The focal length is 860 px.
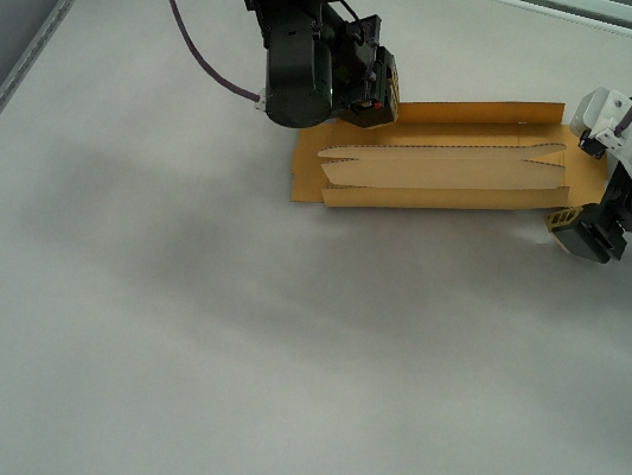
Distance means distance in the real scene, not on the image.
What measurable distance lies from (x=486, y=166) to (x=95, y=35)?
1.757 ft

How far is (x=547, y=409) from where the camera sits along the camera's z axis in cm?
77.8

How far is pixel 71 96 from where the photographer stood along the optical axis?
1.003 metres

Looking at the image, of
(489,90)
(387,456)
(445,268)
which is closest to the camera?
(387,456)

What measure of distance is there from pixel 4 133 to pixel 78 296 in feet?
0.783

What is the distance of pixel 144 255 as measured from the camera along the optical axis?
2.957ft

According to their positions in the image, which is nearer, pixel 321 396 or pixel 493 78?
pixel 321 396

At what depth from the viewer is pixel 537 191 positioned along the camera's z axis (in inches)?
32.63

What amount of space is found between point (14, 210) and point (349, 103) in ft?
1.321

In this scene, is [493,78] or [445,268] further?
[493,78]

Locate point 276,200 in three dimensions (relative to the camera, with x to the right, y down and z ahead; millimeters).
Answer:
(-41, -39, 906)

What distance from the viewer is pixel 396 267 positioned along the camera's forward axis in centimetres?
85.5

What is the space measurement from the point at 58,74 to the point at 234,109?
229mm

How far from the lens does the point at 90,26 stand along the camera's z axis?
1.043 metres

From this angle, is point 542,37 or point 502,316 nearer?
point 502,316

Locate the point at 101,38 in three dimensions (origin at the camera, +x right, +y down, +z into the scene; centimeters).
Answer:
(-25.9, -24.0, 103.3)

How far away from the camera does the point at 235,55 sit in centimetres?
99.3

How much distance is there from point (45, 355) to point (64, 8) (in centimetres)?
50.6

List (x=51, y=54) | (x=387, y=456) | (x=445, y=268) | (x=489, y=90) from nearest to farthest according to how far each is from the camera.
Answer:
(x=387, y=456)
(x=445, y=268)
(x=489, y=90)
(x=51, y=54)

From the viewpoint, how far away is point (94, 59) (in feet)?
3.348

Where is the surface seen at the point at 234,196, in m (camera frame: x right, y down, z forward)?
(-0.087, -0.044, 0.915)

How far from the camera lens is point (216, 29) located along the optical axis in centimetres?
101.3

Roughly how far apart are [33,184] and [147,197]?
138 millimetres
